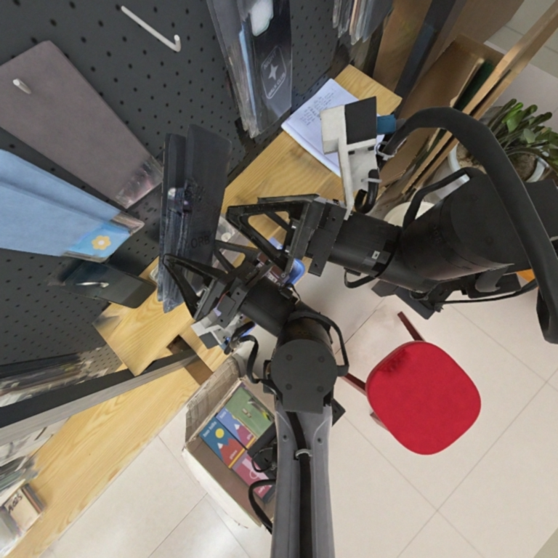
sensor-to-cardboard box located at [211, 478] distance: 29.9 inches.
depth to the bagged case located at [107, 158]: 12.0 inches.
farther from camera (the red stool located at [435, 385] vs the hanging blue cases located at [41, 205]): The red stool.
direct distance the red stool located at [435, 385]–the dark cases located at [183, 163]: 30.3 inches.
depth at pixel [443, 54]: 16.6 inches.
